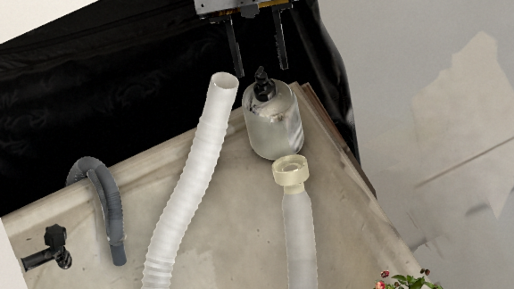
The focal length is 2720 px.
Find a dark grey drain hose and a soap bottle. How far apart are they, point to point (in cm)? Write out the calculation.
Dark grey drain hose: pixel (116, 234), depth ≈ 369.3 cm
Soap bottle: pixel (275, 120), depth ≈ 365.5 cm
Gap across the image ≈ 26.7 cm
Depth gap = 369.3 − 365.5 = 3.8 cm
Distance = √(gap across the image² + depth gap²) = √(26.7² + 3.8²) = 27.0 cm
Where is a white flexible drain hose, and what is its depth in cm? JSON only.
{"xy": [178, 202], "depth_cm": 370.2}
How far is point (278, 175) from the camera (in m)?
3.66
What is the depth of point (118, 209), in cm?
368.6
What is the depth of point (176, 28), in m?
3.79
